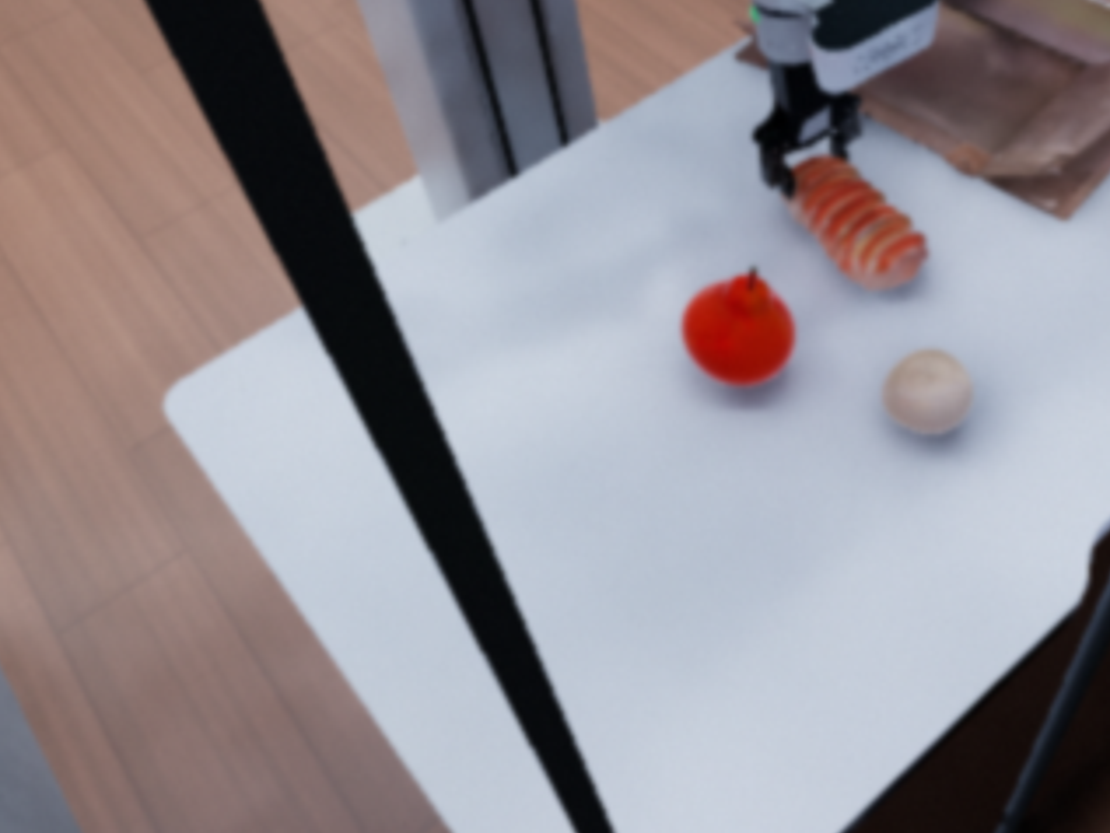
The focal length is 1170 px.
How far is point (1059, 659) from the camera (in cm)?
150.2
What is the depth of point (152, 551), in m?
1.72
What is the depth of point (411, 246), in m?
1.02
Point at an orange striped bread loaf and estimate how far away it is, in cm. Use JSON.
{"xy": [824, 183], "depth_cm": 96.3}
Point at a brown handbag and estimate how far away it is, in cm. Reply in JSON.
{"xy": [1034, 99], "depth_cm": 107.2}
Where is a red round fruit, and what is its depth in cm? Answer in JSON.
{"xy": [716, 341], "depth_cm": 85.6}
